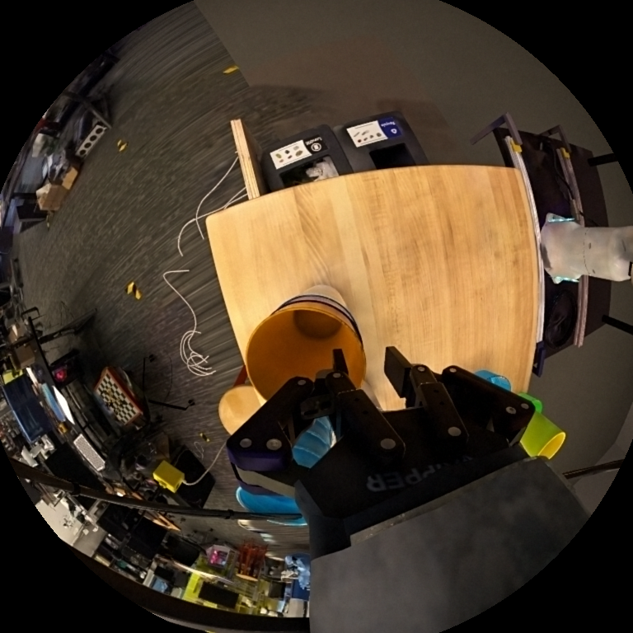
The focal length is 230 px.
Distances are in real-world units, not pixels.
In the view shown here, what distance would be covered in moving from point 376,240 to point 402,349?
0.598ft

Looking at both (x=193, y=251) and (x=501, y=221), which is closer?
(x=501, y=221)

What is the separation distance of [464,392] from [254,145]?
38.17 inches

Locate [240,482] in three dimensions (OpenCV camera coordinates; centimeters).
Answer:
(-3.0, 6.5, 7.3)

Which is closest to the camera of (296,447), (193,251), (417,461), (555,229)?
(417,461)

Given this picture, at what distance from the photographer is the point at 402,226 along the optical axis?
319 mm

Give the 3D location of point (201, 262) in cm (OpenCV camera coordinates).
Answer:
(-71.7, -33.7, 131.2)

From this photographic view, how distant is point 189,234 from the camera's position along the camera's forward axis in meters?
1.269

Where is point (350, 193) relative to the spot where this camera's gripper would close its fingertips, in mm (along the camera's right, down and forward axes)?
(17, -214, 146)

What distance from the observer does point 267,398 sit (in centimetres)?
17.4

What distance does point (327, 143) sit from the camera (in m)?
0.674

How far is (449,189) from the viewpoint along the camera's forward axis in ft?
0.966

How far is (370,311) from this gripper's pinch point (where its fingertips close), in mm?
200

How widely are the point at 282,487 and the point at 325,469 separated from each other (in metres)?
0.018

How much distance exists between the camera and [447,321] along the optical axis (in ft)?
1.149

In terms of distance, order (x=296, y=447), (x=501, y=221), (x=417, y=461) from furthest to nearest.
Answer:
1. (x=501, y=221)
2. (x=296, y=447)
3. (x=417, y=461)

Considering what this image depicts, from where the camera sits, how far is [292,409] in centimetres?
9.7

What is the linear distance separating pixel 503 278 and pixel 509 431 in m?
0.375

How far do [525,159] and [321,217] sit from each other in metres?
0.585

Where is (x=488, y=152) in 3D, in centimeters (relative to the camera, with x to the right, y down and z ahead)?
(113.9, -108.4, 97.8)

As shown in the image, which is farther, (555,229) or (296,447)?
(555,229)

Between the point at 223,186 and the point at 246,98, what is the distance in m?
0.672

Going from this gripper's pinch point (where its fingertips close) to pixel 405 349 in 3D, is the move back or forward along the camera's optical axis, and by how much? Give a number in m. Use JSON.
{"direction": "forward", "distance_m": 0.202}

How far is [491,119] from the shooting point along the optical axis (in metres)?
0.889

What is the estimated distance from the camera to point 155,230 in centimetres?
127.2

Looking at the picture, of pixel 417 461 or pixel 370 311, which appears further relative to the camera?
pixel 370 311

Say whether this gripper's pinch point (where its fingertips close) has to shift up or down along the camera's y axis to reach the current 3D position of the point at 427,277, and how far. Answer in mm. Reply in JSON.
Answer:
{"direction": "up", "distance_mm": 92}
